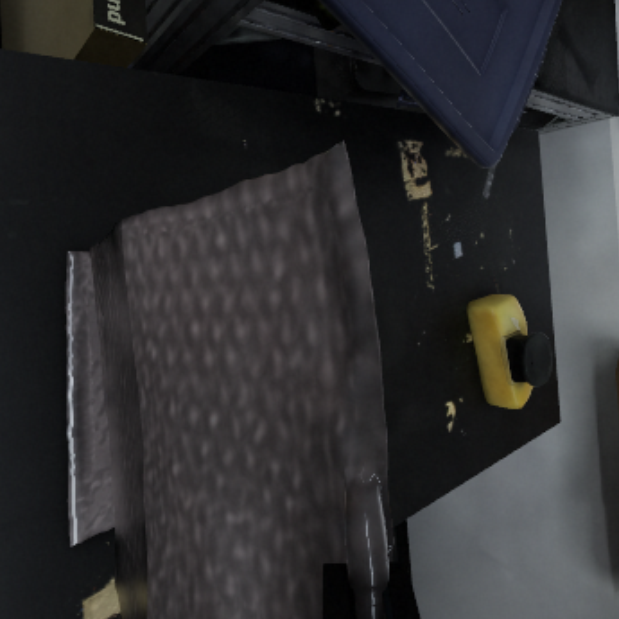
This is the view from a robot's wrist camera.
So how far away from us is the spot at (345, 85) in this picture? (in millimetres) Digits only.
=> 581
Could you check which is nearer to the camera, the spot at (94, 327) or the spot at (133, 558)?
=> spot at (133, 558)
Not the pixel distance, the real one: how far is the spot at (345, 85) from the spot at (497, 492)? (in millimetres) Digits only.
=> 1144
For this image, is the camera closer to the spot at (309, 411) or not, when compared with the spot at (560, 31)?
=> yes
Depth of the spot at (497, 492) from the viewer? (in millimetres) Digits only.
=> 1303
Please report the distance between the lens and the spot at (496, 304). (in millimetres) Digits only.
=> 622
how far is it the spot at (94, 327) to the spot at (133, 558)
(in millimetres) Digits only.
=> 183
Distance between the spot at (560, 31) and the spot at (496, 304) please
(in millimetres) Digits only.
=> 423
